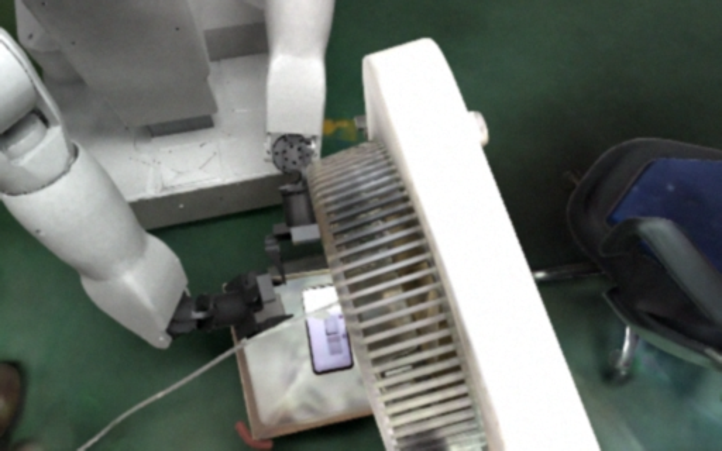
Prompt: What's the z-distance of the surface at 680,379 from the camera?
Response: 120.5 cm.

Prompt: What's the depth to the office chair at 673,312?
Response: 74.9 cm.

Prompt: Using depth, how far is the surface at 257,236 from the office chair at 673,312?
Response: 85.2 cm.

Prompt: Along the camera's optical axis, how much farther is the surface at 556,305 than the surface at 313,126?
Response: 44.2 cm.

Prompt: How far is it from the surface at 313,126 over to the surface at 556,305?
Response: 79.1 cm.

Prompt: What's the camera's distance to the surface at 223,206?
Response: 109.6 cm.

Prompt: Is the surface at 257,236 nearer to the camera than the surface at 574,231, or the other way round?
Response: The surface at 574,231.

